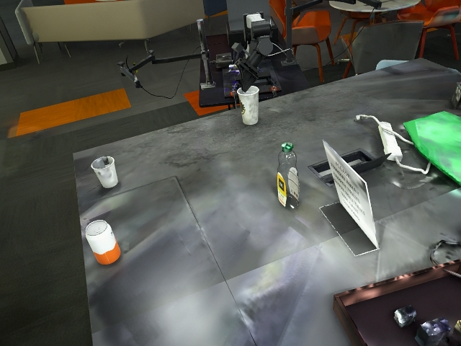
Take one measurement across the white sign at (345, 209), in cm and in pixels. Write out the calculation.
Physical span ~ 29.4 cm
Edge pixels: (333, 149), (355, 256)
Apparent span = sqrt((355 - 333)**2 + (256 - 149)**2) = 109 px
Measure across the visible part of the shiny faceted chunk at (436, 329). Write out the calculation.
Physical span ~ 7.5 cm
Edge pixels: (416, 340), (448, 324)
Apparent span = sqrt((448 - 416)**2 + (340 - 324)**2) = 36 px
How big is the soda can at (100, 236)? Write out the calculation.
Physical span ~ 13.0 cm
Edge pixels: (93, 221), (112, 262)
Apparent span = sqrt((112 - 93)**2 + (262 - 221)**2) = 45 px
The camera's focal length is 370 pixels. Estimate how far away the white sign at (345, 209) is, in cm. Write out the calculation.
Distance = focal length * physical span / apparent span = 370 * 29.4 / 109 = 99.8 cm
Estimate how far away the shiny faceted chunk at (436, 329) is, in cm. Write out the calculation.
Distance = focal length * physical span / apparent span = 370 * 7.5 / 36 = 77.1 cm
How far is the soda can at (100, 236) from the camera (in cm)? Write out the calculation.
Distance = focal length * physical span / apparent span = 370 * 13.0 / 45 = 106.9 cm
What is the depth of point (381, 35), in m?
3.002
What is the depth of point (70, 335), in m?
1.991
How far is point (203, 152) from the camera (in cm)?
148.5
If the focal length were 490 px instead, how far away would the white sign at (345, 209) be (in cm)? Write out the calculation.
Distance = focal length * physical span / apparent span = 490 * 29.4 / 109 = 132.2 cm
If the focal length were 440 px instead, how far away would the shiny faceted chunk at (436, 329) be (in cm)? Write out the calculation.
Distance = focal length * physical span / apparent span = 440 * 7.5 / 36 = 91.7 cm
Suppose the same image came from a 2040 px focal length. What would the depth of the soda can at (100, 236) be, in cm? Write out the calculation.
Distance = focal length * physical span / apparent span = 2040 * 13.0 / 45 = 589.3 cm
